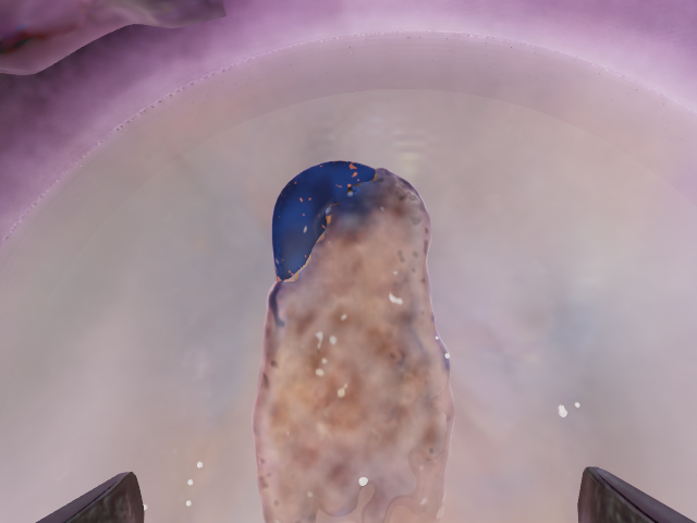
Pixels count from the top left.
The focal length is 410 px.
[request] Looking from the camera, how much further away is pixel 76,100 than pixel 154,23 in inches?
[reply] Around 1.6 inches.
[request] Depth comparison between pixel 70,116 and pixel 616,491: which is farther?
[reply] Pixel 70,116.
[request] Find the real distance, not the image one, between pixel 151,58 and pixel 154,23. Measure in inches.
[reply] Around 2.0 inches.
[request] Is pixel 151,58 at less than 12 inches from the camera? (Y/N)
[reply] Y.
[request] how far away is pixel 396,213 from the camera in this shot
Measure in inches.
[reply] Around 6.9 inches.
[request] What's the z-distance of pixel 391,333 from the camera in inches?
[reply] Around 6.6 inches.
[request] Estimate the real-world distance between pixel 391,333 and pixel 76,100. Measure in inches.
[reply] Around 6.4 inches.
